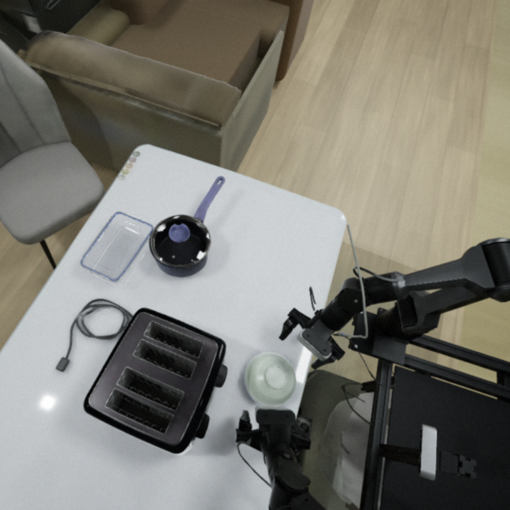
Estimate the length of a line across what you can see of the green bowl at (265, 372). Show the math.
Real size ≈ 12.5 cm
Edges: (245, 379), (296, 379)
Size in the image = 296 − 245 = 51 px
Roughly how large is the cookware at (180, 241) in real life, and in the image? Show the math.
Real size ≈ 16.9 cm
Edges: (150, 241), (211, 241)
Size in the image = 211 − 150 = 61 px
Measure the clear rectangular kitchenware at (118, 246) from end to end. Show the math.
Real size ≈ 20.9 cm
Edges: (96, 278), (139, 218)
Size in the image = √((139 − 96)² + (278 − 218)²) = 74 px
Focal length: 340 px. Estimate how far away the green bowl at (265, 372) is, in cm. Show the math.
Depth = focal length × real size / size in the image = 340 × 12.5 / 51 = 83.3 cm
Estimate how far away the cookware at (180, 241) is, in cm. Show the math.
Depth = focal length × real size / size in the image = 340 × 16.9 / 61 = 94.2 cm
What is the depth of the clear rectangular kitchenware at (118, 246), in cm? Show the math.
Depth = focal length × real size / size in the image = 340 × 20.9 / 74 = 96.0 cm
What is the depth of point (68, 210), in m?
1.421
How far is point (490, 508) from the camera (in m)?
0.842
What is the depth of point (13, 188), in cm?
144.9
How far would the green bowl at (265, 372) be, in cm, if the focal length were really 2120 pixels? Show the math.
Depth = focal length × real size / size in the image = 2120 × 12.5 / 51 = 519.6 cm
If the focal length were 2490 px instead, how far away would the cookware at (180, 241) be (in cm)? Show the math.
Depth = focal length × real size / size in the image = 2490 × 16.9 / 61 = 689.9 cm
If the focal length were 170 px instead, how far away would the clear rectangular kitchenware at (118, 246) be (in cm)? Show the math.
Depth = focal length × real size / size in the image = 170 × 20.9 / 74 = 48.0 cm
